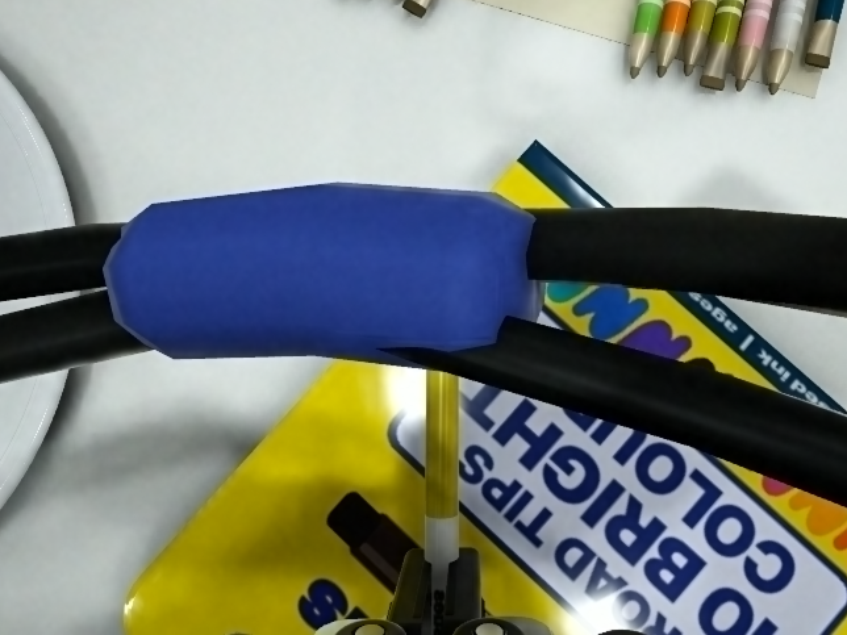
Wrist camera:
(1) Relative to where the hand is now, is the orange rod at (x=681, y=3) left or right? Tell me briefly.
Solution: Confirmed: right.
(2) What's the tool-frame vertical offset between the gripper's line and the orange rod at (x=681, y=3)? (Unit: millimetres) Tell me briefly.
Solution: Nudge it 150 mm up.
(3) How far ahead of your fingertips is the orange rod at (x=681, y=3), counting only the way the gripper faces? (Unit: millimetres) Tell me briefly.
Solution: Estimated 30 mm.
